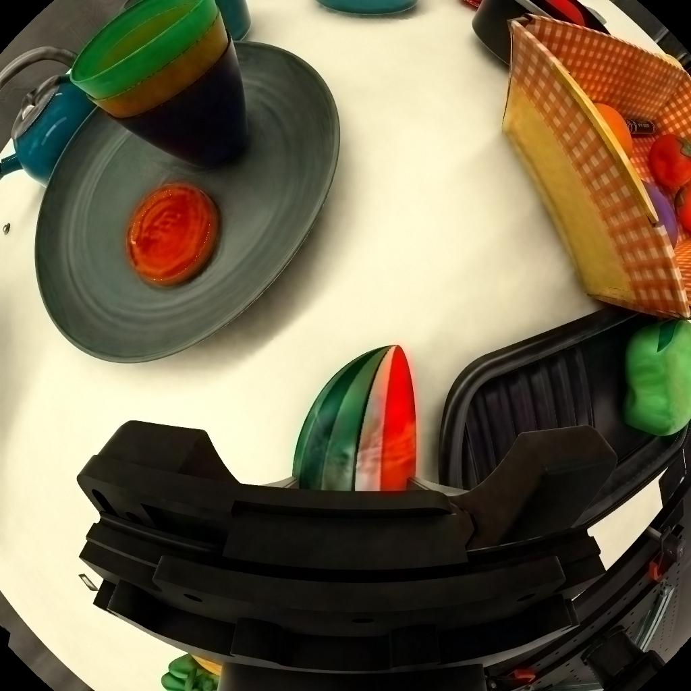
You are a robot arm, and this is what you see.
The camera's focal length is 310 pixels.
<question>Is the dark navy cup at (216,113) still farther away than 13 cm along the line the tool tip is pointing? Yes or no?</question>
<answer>no</answer>
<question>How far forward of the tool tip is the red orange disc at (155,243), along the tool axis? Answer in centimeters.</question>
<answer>7.2 cm</answer>
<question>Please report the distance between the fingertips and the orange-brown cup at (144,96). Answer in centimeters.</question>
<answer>21.1 cm</answer>
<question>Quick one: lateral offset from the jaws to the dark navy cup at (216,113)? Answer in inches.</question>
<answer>left 2.9 in</answer>
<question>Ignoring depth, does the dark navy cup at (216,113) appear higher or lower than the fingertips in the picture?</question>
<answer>higher</answer>
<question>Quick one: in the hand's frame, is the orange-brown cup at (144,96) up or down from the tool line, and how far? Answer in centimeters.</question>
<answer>up 18.9 cm</answer>
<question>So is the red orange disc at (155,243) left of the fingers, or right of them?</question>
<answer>left</answer>
